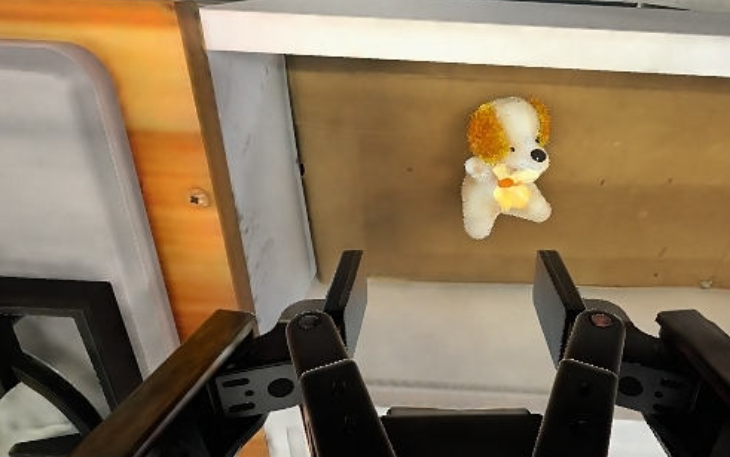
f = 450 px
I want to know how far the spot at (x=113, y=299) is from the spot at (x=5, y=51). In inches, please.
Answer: roughly 3.2 inches
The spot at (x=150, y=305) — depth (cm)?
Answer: Close to 18.2 centimeters.
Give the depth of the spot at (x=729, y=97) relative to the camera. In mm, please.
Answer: Roughly 192 millimeters.
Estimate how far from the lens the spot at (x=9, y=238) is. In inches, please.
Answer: Roughly 6.8 inches from the viewpoint.
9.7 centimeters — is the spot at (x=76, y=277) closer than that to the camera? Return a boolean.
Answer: false
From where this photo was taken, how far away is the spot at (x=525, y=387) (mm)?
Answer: 210 millimeters, roughly.
